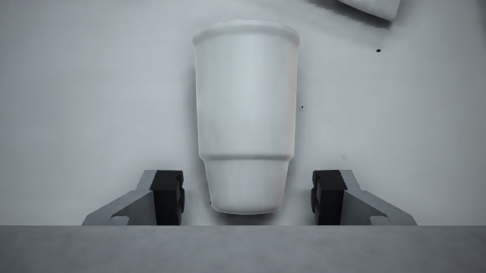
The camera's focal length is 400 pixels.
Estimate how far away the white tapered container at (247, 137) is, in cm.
15.0
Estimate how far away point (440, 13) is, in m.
0.201
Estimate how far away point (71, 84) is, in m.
0.191
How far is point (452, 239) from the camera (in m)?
0.104
